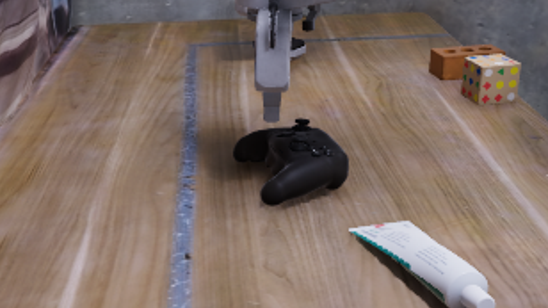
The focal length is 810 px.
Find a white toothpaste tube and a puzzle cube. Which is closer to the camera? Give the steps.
White toothpaste tube: pixel (413, 250), depth ≈ 70.3 cm
Puzzle cube: pixel (493, 82), depth ≈ 111.5 cm
Comparison: 70.3 < 111.5
Answer: white toothpaste tube
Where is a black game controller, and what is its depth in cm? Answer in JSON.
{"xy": [312, 157], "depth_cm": 86.6}
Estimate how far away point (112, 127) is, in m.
1.125
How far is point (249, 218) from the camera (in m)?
0.838
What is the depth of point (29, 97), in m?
1.280
